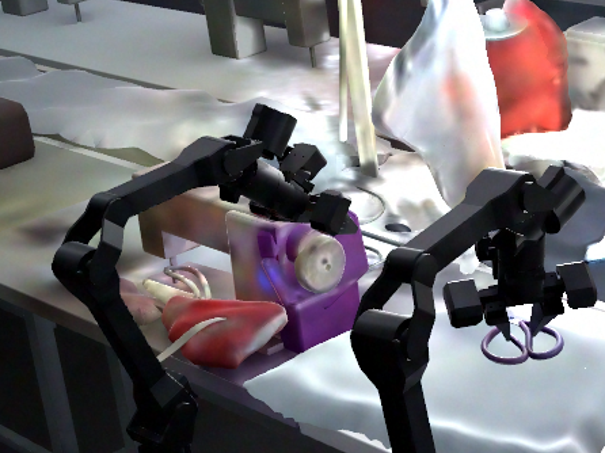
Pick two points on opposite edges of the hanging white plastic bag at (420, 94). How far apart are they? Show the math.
True size ~ 21.1 cm
Edges: (371, 104), (493, 80)
Size in pixels = sqrt((493 - 371)**2 + (104 - 80)**2) = 124 px
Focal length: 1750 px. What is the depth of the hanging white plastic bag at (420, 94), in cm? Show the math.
Distance = focal length * true size / size in pixels = 1750 * 21.1 / 124 = 297.8 cm
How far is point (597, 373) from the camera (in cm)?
256.0
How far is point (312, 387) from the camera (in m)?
2.641
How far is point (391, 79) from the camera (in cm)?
287.3
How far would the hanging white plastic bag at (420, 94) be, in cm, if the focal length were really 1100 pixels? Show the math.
Distance = focal length * true size / size in pixels = 1100 * 21.1 / 124 = 187.2 cm
